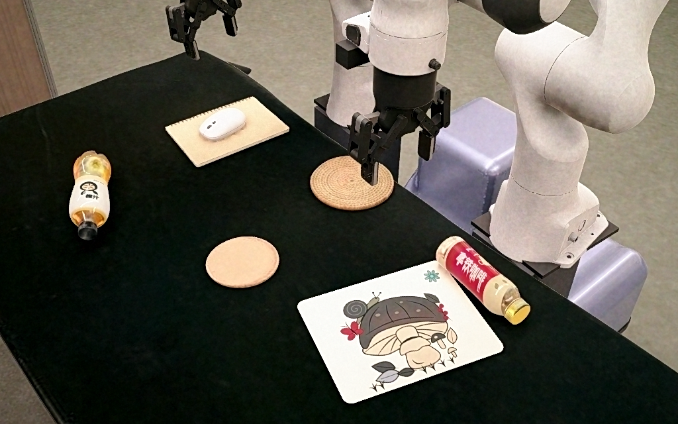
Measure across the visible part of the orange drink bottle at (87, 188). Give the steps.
Physical span ≈ 5.8 cm
Opposite edges: (73, 187), (107, 190)
Span in pixels = √((107 - 73)² + (190 - 187)²) = 34 px
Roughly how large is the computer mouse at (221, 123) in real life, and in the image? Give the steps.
Physical span ≈ 10.0 cm
Opposite edges: (201, 134), (243, 113)
Span in pixels = √((243 - 201)² + (134 - 113)²) = 47 px
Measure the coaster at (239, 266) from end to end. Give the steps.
Physical span ≈ 12.3 cm
Opposite edges: (206, 262), (278, 262)
Span in pixels = 278 - 206 = 72 px
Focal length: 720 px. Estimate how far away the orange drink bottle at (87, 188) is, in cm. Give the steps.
Depth = focal length × physical span / span in pixels = 720 × 5.8 / 34 = 122.8 cm
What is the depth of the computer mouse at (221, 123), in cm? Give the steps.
Depth = focal length × physical span / span in pixels = 720 × 10.0 / 47 = 153.2 cm
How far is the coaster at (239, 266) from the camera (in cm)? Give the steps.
Depth = focal length × physical span / span in pixels = 720 × 12.3 / 72 = 123.0 cm
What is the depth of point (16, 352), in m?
1.09
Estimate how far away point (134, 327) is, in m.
1.13
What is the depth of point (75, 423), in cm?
99.8
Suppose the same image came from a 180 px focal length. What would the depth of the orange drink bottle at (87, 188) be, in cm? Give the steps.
Depth = focal length × physical span / span in pixels = 180 × 5.8 / 34 = 30.7 cm
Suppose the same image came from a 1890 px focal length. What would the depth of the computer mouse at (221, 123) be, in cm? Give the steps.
Depth = focal length × physical span / span in pixels = 1890 × 10.0 / 47 = 402.1 cm
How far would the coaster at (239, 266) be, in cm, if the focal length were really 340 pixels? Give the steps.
Depth = focal length × physical span / span in pixels = 340 × 12.3 / 72 = 58.1 cm
